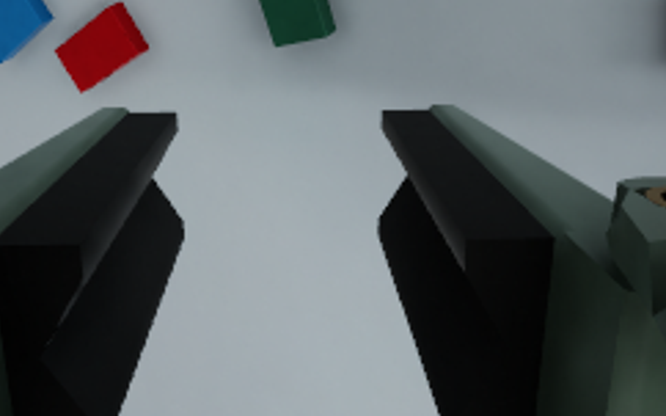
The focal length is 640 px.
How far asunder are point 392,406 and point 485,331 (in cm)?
22.4

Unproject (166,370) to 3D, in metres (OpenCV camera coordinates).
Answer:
(-0.091, 0.087, 0.355)

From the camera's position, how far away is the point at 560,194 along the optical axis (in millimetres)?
63

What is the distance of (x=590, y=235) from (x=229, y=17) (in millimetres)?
183

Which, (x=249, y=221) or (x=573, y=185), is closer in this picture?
(x=573, y=185)

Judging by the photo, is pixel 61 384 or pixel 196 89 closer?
pixel 61 384

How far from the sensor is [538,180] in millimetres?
66

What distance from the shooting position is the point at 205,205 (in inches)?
10.62

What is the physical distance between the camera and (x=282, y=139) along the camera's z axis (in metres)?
0.230

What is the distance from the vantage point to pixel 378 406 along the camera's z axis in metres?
0.281

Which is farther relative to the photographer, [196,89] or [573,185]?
[196,89]

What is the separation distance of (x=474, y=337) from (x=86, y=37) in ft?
0.731

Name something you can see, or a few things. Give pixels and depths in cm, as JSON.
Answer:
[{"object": "blue domino", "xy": [26, 20], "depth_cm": 25.4}, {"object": "green domino", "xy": [284, 1], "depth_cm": 19.2}, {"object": "red domino", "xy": [116, 39], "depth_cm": 23.4}]

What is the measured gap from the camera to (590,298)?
0.050 m

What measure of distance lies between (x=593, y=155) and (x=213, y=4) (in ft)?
0.426

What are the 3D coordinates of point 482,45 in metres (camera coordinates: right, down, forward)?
(0.041, -0.046, 0.178)

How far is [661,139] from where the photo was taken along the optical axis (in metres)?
0.169

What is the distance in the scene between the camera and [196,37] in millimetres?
225
